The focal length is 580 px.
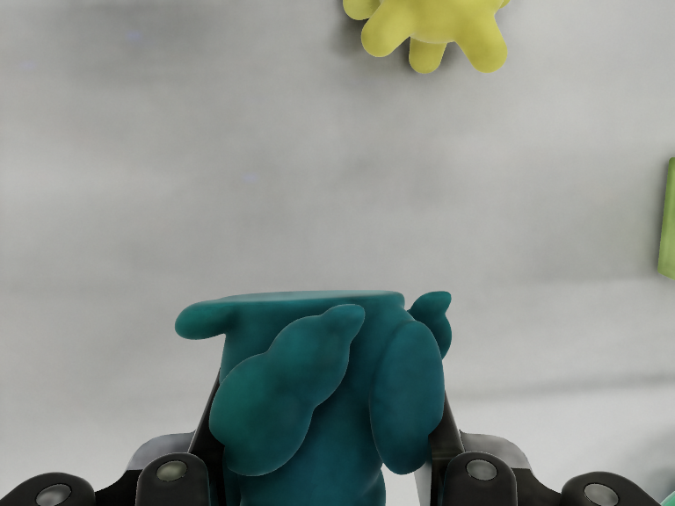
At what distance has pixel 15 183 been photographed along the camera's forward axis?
9.44 inches

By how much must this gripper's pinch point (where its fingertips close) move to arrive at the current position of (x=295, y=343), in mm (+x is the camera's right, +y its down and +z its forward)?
(-6, -18, -43)

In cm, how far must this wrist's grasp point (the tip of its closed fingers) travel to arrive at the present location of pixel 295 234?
11.6

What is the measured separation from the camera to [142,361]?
26.5 centimetres

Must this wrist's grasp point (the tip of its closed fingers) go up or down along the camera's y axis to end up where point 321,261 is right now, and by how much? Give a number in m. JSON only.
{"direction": "up", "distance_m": 0.031}

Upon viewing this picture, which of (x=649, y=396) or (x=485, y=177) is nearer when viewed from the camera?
(x=485, y=177)

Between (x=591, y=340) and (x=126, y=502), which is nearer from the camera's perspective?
(x=126, y=502)

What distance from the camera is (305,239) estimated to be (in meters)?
0.256

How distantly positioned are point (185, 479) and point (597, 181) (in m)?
0.226

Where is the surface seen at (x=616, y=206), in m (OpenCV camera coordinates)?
(0.126, -0.021, 0.263)

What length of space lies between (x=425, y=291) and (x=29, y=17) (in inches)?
7.76

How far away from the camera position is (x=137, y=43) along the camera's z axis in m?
0.230

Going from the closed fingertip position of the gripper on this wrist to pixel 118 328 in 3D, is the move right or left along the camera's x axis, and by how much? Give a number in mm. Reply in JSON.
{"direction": "left", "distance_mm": 96}

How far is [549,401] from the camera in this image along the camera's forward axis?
287mm

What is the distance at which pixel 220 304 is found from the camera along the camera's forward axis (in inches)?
4.91

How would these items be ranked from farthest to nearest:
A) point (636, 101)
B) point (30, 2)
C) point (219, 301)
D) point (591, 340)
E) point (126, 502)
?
1. point (591, 340)
2. point (636, 101)
3. point (30, 2)
4. point (219, 301)
5. point (126, 502)

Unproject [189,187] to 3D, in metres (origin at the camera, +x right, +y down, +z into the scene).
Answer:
(-0.063, -0.028, 0.246)

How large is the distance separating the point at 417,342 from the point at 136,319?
181 mm

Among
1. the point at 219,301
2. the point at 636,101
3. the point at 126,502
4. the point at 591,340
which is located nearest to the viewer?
the point at 126,502

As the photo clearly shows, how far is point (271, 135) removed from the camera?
243 millimetres

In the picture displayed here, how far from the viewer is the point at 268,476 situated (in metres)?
0.118

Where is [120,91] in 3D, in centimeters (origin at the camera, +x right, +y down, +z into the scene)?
(-8.7, -6.5, 23.4)

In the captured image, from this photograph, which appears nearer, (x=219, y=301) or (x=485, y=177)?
(x=219, y=301)

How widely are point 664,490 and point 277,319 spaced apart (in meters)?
0.287

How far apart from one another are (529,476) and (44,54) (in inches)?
8.91

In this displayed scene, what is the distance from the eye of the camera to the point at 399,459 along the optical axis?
11.2 cm

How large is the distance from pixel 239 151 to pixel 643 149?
0.177 meters
